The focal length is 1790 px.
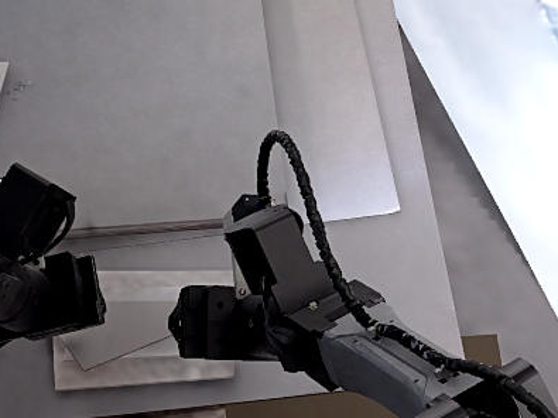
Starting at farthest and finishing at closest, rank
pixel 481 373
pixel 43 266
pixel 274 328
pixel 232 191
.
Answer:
pixel 232 191 > pixel 43 266 > pixel 274 328 > pixel 481 373

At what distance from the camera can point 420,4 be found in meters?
2.912

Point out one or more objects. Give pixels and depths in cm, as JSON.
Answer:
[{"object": "small offcut", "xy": [140, 295], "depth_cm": 170.4}, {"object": "large white sheet", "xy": [506, 88], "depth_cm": 283.3}, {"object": "flat rectangular board", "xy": [167, 372], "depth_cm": 167.0}]

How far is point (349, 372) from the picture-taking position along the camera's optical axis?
136.1 cm

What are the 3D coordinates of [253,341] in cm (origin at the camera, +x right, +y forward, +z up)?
(-2.2, 152.6, -11.3)

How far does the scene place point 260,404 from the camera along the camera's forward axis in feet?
7.035

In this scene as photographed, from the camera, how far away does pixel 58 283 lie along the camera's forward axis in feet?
5.078

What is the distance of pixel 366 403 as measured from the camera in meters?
2.154

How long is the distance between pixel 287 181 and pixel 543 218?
1.124 m

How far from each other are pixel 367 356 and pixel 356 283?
113 mm

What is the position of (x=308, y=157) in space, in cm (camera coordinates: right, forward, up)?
(3.0, 180.1, 5.2)

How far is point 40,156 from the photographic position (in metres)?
1.762

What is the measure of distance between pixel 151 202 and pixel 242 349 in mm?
242

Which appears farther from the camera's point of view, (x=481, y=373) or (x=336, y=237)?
(x=336, y=237)

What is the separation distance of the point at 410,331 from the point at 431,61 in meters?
1.609

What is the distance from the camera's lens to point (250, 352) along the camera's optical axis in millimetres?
1553

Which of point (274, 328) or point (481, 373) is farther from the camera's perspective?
point (274, 328)

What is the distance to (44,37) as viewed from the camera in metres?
1.833
